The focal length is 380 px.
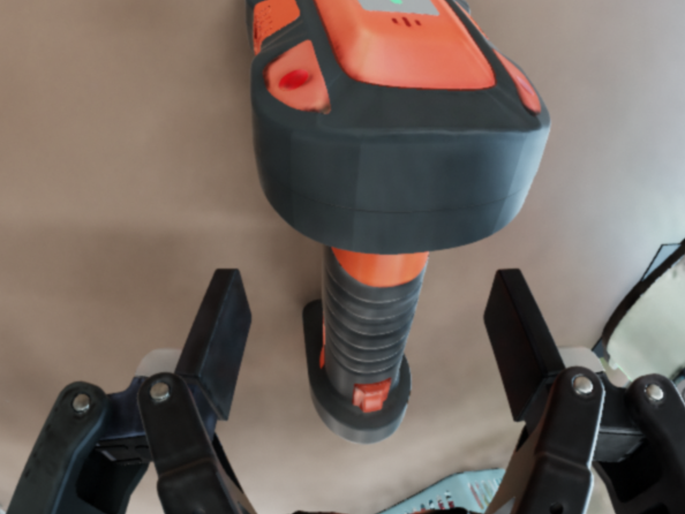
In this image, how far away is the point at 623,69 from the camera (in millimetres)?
157

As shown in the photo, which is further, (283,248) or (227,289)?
(283,248)

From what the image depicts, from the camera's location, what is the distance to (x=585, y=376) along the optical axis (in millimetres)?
68

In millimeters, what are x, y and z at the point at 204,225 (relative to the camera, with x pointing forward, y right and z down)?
(171, -64, -14)

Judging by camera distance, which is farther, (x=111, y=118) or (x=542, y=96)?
(x=542, y=96)

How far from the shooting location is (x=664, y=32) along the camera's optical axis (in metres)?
0.144

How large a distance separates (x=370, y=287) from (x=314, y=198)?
4.6cm

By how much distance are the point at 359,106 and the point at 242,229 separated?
0.128m

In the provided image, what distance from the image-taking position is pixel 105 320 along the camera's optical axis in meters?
0.195

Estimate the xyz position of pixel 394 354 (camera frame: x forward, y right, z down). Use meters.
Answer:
(0.139, 0.019, 0.036)

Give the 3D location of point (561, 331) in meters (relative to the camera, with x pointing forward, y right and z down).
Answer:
(0.311, 0.201, 0.072)

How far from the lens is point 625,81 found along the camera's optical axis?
0.533 feet

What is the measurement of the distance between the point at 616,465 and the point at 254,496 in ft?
1.542

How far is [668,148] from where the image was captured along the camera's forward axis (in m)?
0.202

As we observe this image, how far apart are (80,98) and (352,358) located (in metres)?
0.150

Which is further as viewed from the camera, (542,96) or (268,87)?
(542,96)

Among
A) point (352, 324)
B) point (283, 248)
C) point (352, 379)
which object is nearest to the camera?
point (352, 324)

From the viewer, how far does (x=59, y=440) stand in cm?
5.7

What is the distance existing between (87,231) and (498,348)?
0.182 metres

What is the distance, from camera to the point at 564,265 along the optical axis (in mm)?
250

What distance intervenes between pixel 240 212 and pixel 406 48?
0.403ft

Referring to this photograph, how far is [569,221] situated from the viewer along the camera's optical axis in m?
0.222

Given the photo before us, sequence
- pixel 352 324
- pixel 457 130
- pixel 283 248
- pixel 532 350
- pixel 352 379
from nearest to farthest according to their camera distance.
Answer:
pixel 457 130
pixel 532 350
pixel 352 324
pixel 352 379
pixel 283 248
